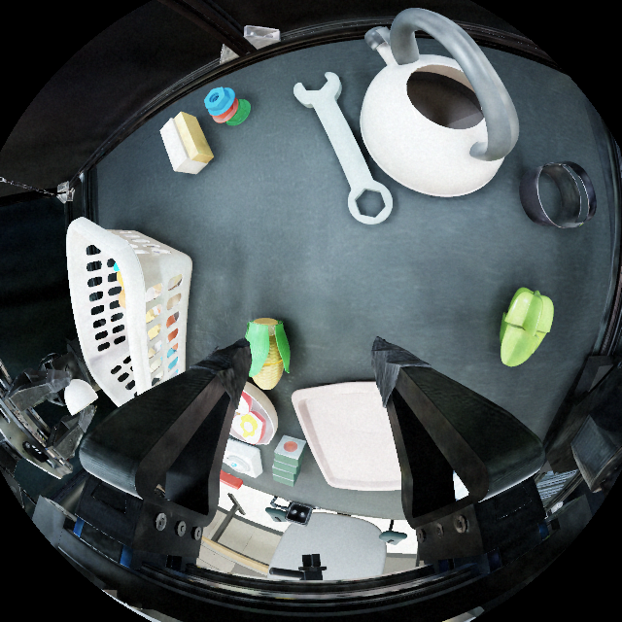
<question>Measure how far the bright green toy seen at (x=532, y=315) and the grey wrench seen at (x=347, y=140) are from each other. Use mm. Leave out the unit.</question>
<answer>212</answer>
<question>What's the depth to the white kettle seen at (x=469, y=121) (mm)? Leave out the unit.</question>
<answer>131</answer>
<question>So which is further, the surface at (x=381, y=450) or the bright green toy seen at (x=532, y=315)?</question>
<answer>surface at (x=381, y=450)</answer>
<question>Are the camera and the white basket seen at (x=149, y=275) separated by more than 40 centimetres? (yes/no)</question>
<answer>no</answer>
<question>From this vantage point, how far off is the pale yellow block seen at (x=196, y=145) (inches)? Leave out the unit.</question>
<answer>7.3</answer>
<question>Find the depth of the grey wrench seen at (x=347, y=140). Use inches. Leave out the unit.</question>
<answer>6.6</answer>
